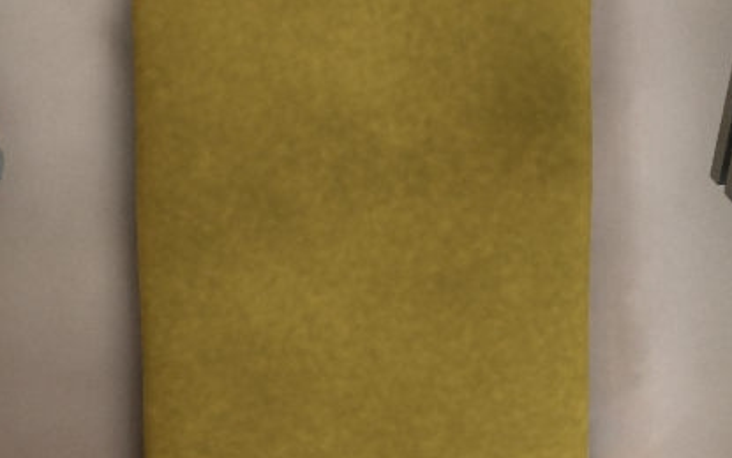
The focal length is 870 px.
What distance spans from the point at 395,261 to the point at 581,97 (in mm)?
37

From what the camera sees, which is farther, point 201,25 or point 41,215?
point 41,215

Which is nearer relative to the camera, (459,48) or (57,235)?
(459,48)

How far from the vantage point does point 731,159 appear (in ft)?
0.306

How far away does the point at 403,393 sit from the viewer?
13.3 centimetres

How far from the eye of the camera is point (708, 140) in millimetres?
142

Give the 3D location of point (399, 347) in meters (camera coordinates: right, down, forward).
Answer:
(0.005, 0.018, 0.132)

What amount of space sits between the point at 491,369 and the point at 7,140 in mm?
87

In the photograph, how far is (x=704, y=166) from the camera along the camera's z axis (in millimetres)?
143

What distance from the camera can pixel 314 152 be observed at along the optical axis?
0.418 feet

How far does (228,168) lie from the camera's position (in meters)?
0.128

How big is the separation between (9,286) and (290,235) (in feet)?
0.171

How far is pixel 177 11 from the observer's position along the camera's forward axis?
0.125 metres

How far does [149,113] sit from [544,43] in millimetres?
59

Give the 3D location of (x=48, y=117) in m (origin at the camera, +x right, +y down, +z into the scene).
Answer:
(-0.053, -0.019, 0.143)

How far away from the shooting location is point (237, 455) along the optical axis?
0.441ft

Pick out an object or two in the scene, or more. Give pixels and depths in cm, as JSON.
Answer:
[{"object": "yellow sponge", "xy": [378, 180], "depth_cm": 12.9}]
